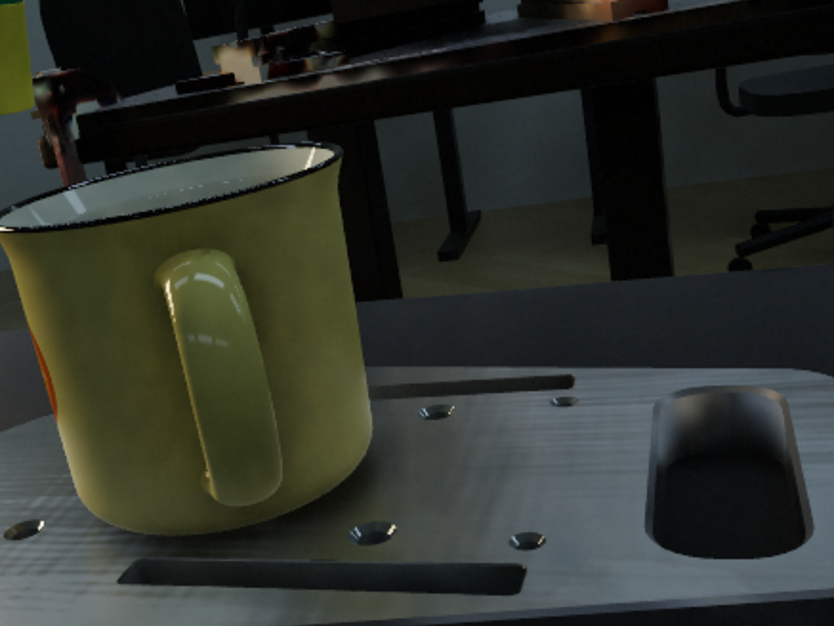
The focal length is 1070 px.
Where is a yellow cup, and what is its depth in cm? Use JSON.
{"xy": [262, 415], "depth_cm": 22.3}
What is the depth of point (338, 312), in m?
0.275
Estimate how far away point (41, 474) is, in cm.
33.8
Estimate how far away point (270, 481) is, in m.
0.235
